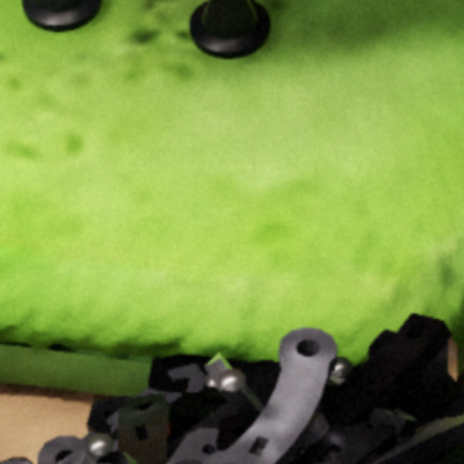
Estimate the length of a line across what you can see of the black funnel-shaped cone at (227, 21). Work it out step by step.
Actual size ≈ 1.4 cm
Opposite edges: (207, 0), (256, 50)
Apparent size = √((256 - 207)² + (50 - 0)²) = 70 px
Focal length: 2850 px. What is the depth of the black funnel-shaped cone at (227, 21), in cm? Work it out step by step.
Distance = focal length × actual size / apparent size = 2850 × 1.4 / 70 = 57.0 cm
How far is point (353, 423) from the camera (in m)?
0.472
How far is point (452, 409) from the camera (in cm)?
48.5
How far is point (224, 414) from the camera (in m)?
0.484
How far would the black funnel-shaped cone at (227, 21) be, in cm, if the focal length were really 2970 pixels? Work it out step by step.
Distance = focal length × actual size / apparent size = 2970 × 1.4 / 70 = 59.4 cm
